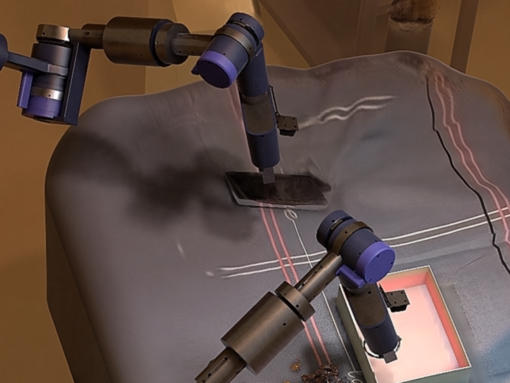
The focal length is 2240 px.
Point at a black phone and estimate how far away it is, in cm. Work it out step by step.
Position in the image: (291, 194)
Opposite edges: (229, 186), (322, 194)
Size in the image = √((322 - 229)² + (194 - 186)²) = 93 px
True size ≈ 15.3 cm
Distance from the camera = focal length · true size / size in the image = 2240 · 15.3 / 93 = 368.5 cm
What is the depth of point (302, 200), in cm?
364.7
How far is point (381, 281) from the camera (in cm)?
353.1
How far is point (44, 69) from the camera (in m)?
3.421
